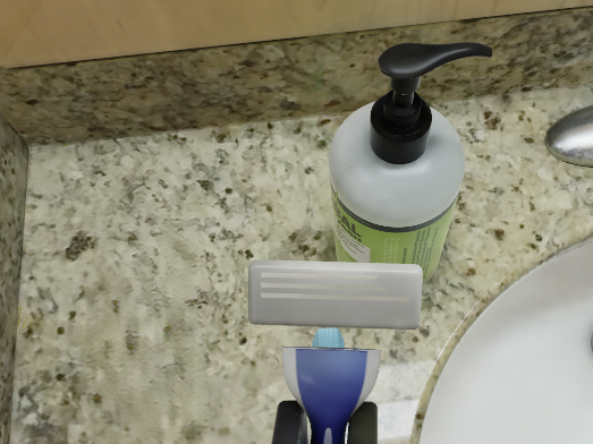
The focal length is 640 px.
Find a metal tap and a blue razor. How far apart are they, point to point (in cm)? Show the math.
Metal tap: pixel (582, 137), depth ≈ 43.0 cm
Blue razor: pixel (369, 295), depth ≈ 13.9 cm
Gap in the image plane ≈ 17.8 cm
Depth gap = 43.0 - 13.9 = 29.1 cm
Distance = √(gap in the image plane² + depth gap²) = √(17.8² + 29.1²) = 34.1 cm
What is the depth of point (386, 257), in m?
0.341
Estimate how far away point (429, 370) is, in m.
0.386
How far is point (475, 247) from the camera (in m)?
0.416
